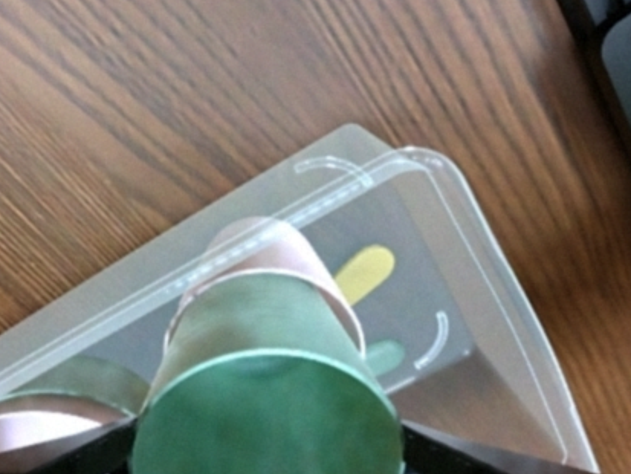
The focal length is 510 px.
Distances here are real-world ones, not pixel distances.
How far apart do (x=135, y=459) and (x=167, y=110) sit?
158 millimetres

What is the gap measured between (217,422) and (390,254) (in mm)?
125

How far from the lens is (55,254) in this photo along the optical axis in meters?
0.254

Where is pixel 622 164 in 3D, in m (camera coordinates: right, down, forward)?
(0.148, -0.035, 0.278)

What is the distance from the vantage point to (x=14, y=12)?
0.683 feet

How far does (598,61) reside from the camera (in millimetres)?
229

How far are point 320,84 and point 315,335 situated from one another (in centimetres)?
13.9

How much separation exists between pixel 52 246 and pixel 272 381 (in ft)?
0.447

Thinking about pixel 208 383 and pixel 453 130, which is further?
pixel 453 130

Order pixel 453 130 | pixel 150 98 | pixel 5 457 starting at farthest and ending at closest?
pixel 453 130 → pixel 150 98 → pixel 5 457

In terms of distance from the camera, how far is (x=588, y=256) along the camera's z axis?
0.978ft

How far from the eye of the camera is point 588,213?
0.287m

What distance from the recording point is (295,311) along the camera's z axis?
0.494 feet

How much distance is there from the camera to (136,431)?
12.7cm

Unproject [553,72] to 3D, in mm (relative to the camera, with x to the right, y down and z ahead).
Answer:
(105, -73, 254)

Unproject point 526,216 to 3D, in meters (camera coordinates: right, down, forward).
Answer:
(0.106, -0.010, 0.283)

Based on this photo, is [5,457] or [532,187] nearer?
[5,457]

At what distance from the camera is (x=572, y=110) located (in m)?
0.262

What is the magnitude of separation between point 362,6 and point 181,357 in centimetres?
17.0

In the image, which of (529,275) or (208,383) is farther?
(529,275)

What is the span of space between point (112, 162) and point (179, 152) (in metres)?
0.033

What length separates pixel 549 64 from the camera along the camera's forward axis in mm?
252

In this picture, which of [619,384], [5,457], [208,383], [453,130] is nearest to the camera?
[5,457]
